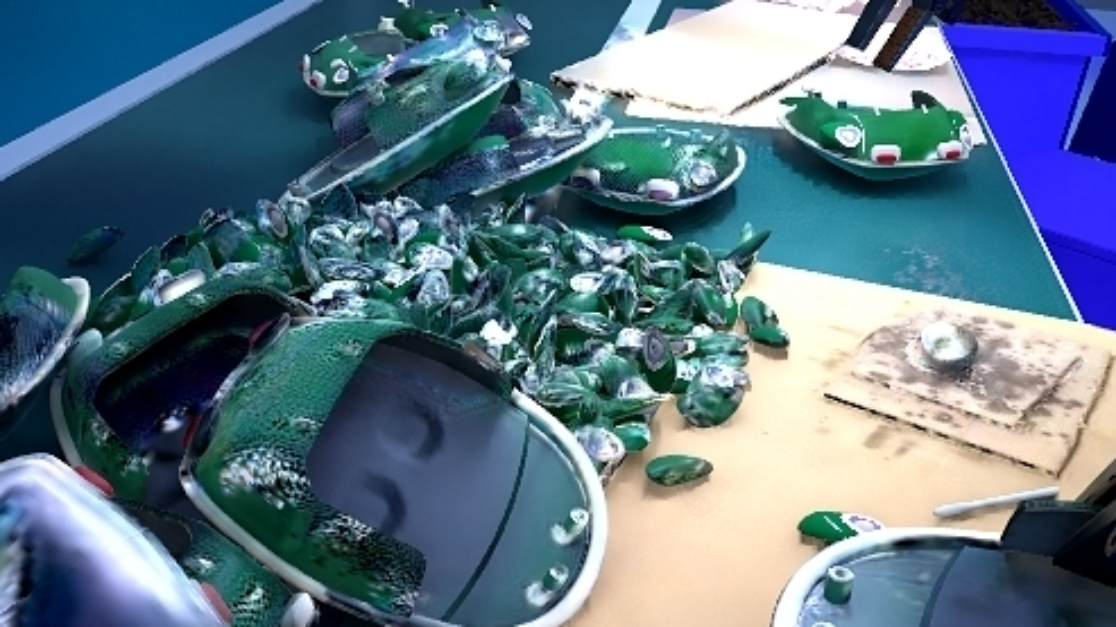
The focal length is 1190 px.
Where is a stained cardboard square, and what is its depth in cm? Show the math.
Location: (1035, 440)
Opposite edges: (867, 338), (1084, 413)
Apparent size = √((1084 − 867)² + (413 − 338)²) = 230 px
Actual size ≈ 13.2 cm
Depth = focal length × actual size / apparent size = 1190 × 13.2 / 230 = 68.3 cm
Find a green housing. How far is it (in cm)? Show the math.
Location: (342, 444)
Opposite edges: (215, 398), (608, 529)
Apparent size = √((608 − 215)² + (529 − 398)²) = 414 px
Actual size ≈ 18.0 cm
Depth = focal length × actual size / apparent size = 1190 × 18.0 / 414 = 51.7 cm
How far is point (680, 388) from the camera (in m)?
0.662
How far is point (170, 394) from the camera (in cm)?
58.0
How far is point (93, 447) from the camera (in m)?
0.532
